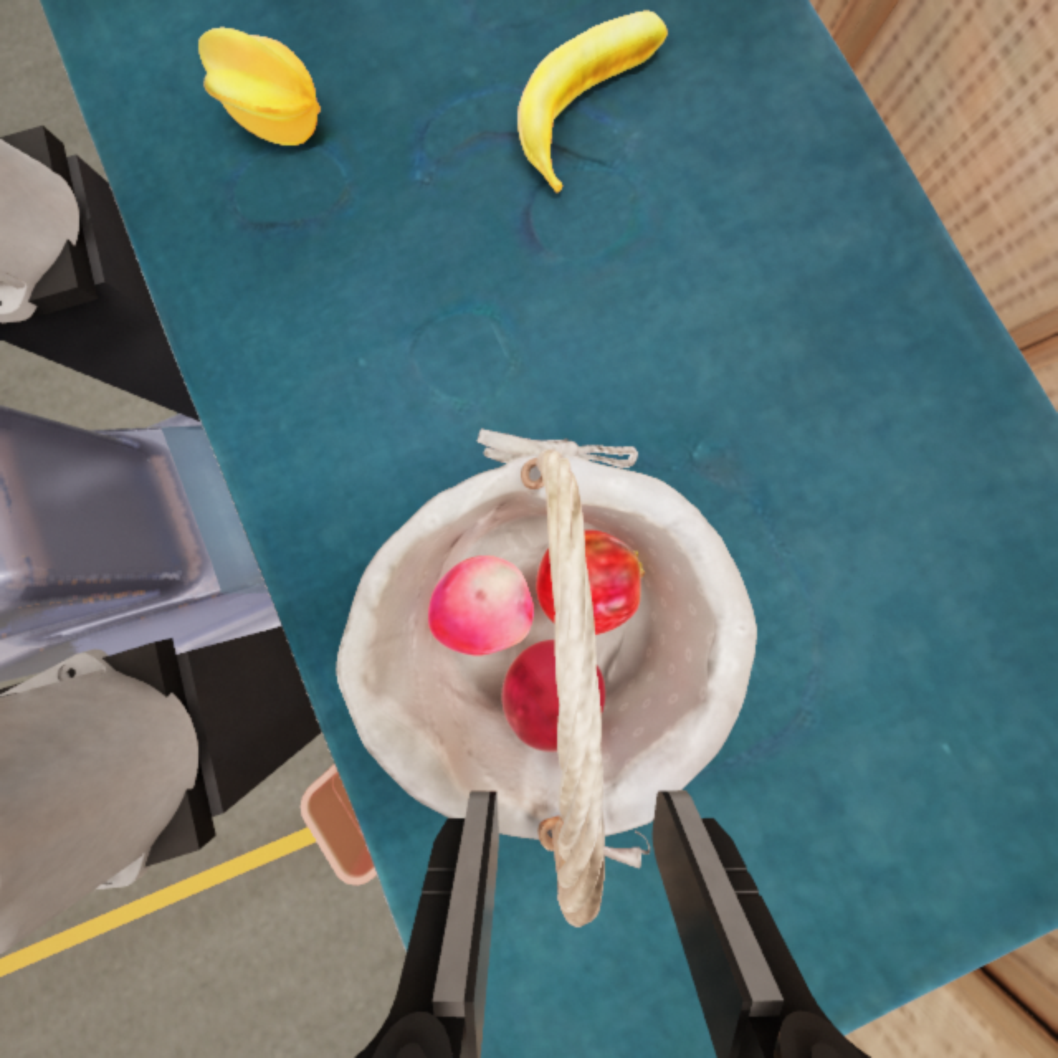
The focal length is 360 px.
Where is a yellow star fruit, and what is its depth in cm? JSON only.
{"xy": [276, 116], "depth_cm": 32.1}
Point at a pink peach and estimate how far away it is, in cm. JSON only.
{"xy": [498, 620], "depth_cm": 24.3}
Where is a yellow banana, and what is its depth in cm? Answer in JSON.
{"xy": [605, 45], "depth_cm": 32.9}
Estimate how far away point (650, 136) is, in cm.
35.2
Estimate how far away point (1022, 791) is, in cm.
30.1
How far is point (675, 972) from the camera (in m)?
0.292
